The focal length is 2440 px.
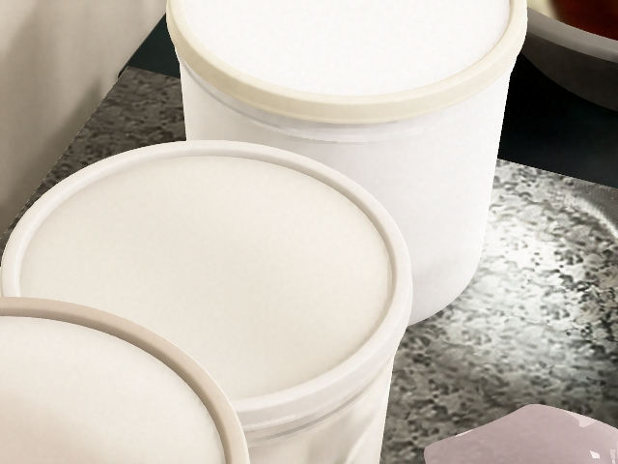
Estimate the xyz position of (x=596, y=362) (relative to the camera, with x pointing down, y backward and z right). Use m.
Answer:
(0.069, -1.293, 0.152)

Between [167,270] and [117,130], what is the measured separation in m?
0.35

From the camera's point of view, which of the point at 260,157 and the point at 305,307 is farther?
the point at 260,157

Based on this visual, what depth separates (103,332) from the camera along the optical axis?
0.95m

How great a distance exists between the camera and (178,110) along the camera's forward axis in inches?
57.09

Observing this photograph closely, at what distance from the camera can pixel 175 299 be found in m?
1.08

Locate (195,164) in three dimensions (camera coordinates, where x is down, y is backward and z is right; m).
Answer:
(-0.032, -1.156, -0.054)

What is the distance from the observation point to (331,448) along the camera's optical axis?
3.539 feet

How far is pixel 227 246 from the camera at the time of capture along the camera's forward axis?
1112 mm

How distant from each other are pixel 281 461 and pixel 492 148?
27.8 centimetres

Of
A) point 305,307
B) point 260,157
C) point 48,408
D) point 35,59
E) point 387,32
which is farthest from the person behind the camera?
point 35,59

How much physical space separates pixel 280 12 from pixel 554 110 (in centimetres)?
30.0

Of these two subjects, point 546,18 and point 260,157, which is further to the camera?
point 546,18

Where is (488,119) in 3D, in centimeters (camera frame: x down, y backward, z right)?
(-5.7, -124.7, 9.1)

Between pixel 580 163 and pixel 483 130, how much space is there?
0.22 meters

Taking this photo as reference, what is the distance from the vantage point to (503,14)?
1.25m

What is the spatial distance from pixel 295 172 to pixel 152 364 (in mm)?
235

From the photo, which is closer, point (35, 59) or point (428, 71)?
point (428, 71)

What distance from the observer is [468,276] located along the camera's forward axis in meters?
1.33

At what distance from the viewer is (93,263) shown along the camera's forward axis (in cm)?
110.2

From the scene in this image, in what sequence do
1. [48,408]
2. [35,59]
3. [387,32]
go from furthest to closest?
1. [35,59]
2. [387,32]
3. [48,408]

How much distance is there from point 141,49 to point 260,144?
0.33 metres

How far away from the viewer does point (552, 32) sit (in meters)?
1.41
